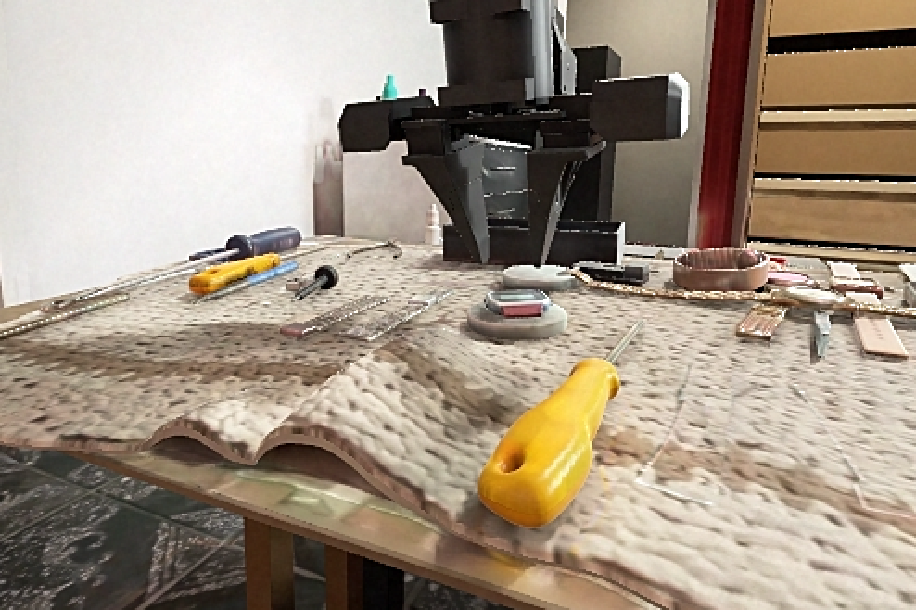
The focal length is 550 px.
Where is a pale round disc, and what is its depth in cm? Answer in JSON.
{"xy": [555, 317], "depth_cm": 30.0}
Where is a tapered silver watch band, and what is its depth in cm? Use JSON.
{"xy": [358, 303], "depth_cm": 35.9}
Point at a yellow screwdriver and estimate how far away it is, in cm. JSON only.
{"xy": [520, 482], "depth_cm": 13.9}
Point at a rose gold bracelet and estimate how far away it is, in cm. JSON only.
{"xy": [753, 262], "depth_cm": 38.3}
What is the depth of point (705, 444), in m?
0.19
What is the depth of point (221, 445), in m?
0.19
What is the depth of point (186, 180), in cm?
151.6
